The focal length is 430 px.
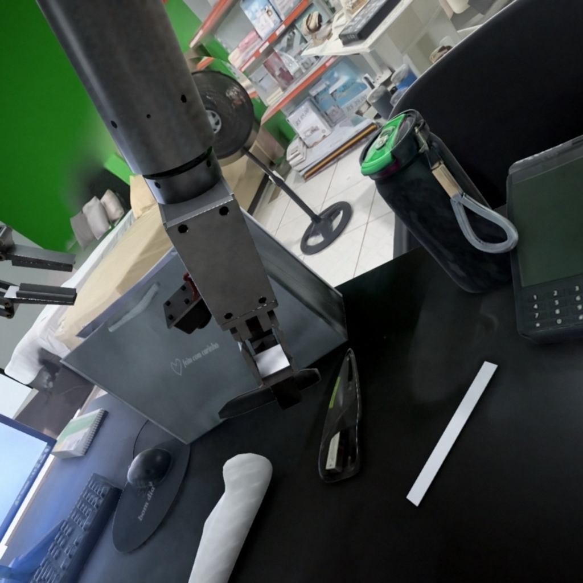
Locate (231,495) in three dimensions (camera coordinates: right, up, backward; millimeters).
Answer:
(-66, -225, -474)

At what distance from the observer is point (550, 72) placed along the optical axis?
796 mm

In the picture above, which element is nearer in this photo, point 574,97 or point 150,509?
point 150,509

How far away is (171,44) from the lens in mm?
196

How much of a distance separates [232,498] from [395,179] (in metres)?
0.375

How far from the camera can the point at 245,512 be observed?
18.41 inches

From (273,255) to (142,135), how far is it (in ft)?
1.176

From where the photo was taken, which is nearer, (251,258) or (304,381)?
(251,258)

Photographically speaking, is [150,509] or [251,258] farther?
[150,509]

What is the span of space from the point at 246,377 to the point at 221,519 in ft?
0.623

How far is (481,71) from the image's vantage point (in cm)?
84.9

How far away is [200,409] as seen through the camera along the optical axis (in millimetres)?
656

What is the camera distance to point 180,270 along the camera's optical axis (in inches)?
19.78

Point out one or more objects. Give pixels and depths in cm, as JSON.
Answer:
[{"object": "computer keyboard", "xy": [78, 529], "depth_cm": 76.5}, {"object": "dark teardrop-shaped container", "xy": [337, 464], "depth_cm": 43.0}, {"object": "white paper strip", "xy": [472, 391], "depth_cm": 38.4}, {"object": "spiral notebook", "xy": [89, 426], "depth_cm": 107.9}]

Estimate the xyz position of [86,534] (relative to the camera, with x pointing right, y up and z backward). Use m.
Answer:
(-0.351, -0.416, -0.735)

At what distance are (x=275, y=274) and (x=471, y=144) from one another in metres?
0.636

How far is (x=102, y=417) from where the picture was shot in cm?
110.5

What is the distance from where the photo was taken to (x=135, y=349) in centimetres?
59.3
